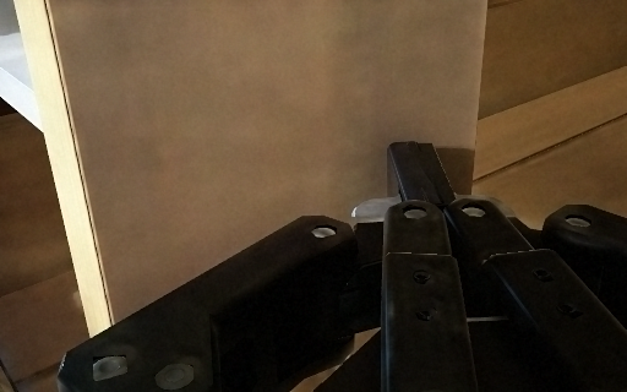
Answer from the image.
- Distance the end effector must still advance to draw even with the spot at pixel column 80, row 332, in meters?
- Around 0.130 m forward.
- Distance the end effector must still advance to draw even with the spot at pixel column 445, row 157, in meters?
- Around 0.015 m forward.
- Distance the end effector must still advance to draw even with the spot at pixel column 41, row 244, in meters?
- Around 0.184 m forward.
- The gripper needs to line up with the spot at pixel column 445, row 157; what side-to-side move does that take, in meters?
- It comes to 0.013 m right.
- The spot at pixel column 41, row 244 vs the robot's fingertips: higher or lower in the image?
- The spot at pixel column 41, row 244 is lower in the image.
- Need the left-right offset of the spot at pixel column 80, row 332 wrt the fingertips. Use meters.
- 0.145 m left or so.
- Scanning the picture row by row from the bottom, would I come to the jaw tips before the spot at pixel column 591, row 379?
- No.
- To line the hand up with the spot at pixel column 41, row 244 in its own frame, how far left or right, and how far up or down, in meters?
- It's 0.180 m left and 0.126 m down in the gripper's frame.
